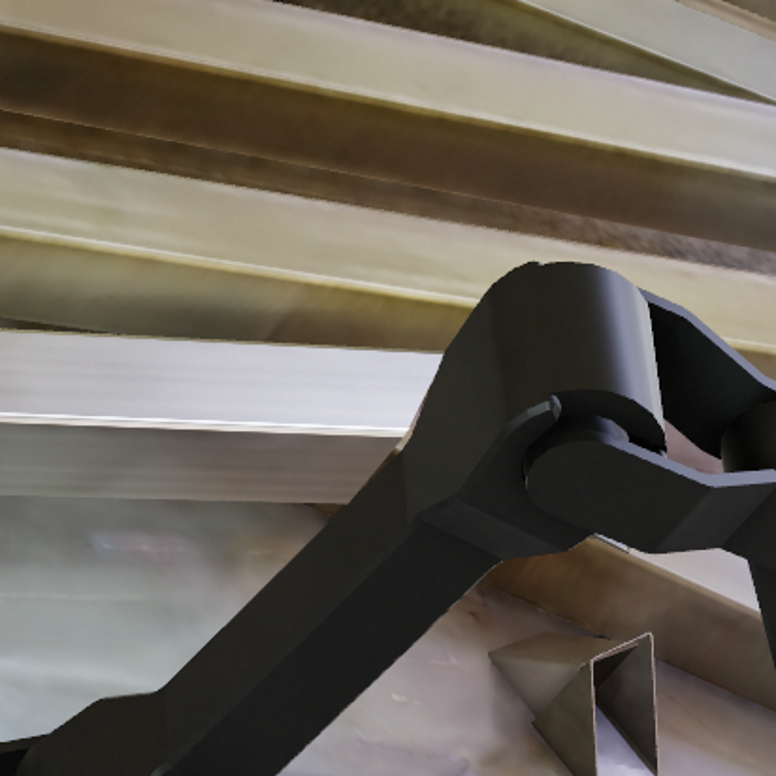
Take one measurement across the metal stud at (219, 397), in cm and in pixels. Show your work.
Physical span ≈ 6.3 cm
Edges: (214, 500), (222, 340)
Span in pixels = √((222 - 214)² + (500 - 340)²) = 160 px
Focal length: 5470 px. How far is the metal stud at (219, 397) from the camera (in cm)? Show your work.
Distance = focal length · physical span / span in pixels = 5470 · 6.3 / 160 = 215.4 cm
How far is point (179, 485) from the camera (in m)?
2.14
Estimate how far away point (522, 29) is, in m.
2.55
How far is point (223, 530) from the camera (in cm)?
223.6
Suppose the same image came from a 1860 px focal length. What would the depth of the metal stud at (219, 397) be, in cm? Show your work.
Distance = focal length · physical span / span in pixels = 1860 · 6.3 / 160 = 73.2 cm
